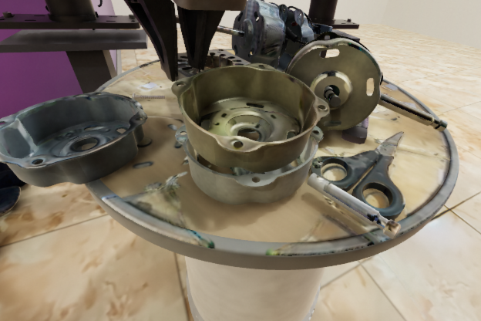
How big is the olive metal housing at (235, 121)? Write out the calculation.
Real size ≈ 8.9 cm
Opposite edges: (188, 138), (315, 94)
Size in pixels = sqrt((315 - 188)^2 + (138 - 94)^2) = 134 px
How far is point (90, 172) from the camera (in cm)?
14.7
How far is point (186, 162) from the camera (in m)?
0.174
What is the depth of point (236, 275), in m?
0.278
